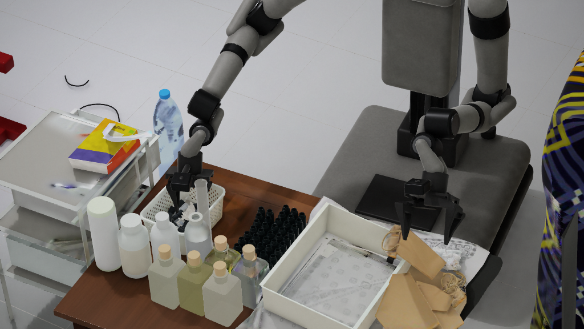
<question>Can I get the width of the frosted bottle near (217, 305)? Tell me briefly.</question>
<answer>About 0.09 m across.</answer>
